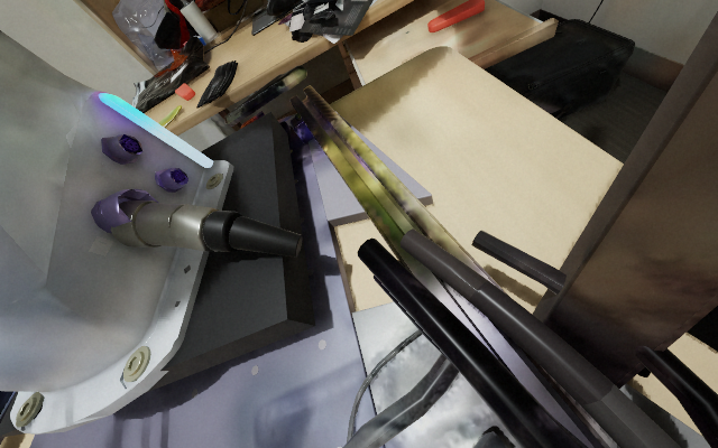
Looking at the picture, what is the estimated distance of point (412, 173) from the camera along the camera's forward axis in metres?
0.202

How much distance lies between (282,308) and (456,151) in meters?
0.179

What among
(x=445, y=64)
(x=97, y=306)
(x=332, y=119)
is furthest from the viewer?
(x=445, y=64)

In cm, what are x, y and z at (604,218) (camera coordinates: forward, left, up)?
(7.1, -7.5, 0.2)

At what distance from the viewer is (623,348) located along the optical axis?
7.2 centimetres

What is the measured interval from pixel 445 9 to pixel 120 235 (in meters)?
0.788

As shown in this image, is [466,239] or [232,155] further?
[232,155]

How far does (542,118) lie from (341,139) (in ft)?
0.531

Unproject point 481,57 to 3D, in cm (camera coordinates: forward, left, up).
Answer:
(43.2, -23.0, 31.2)

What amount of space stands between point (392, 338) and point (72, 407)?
18.2 centimetres

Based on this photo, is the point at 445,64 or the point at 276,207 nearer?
the point at 276,207

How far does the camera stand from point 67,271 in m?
0.110

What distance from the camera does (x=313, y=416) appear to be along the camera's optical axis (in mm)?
127

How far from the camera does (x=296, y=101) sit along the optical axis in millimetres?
252

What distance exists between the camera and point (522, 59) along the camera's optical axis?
1.042 metres

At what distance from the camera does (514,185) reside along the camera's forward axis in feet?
0.536

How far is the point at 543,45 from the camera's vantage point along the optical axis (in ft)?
3.408
